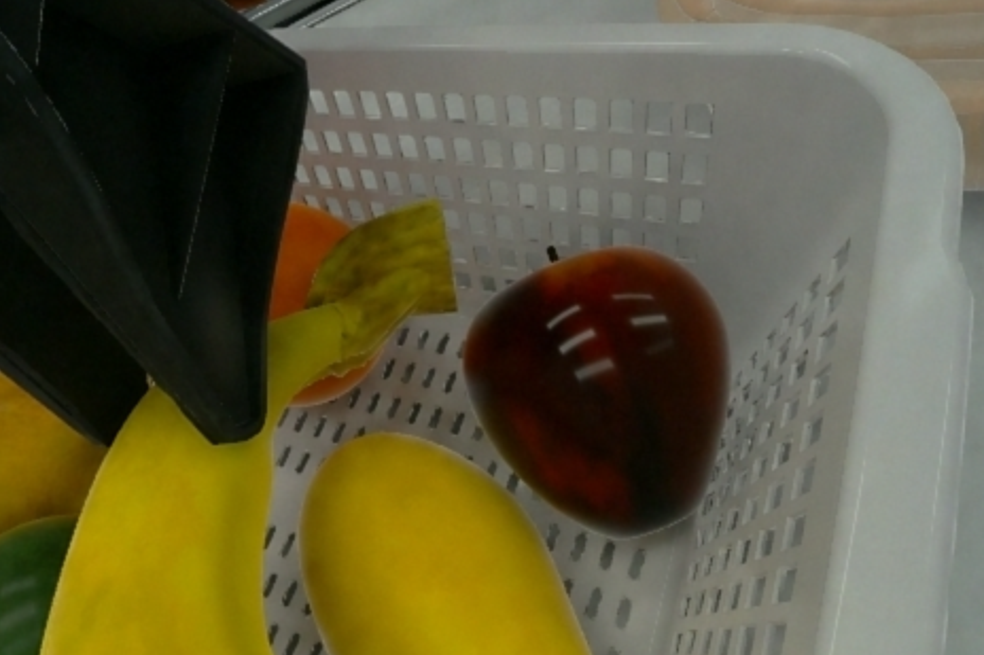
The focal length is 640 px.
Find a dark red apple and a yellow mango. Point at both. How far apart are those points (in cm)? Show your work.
Dark red apple: pixel (618, 444), depth ≈ 15.8 cm
Yellow mango: pixel (380, 575), depth ≈ 15.7 cm
Offset across the image ≈ 6.7 cm
Depth offset = 15.8 − 15.7 = 0.1 cm
Distance = √(offset across the image² + depth offset²) = √(6.7² + 0.1²) = 6.7 cm
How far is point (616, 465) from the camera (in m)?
0.160
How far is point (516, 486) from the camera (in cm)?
23.5
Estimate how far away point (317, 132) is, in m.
0.227
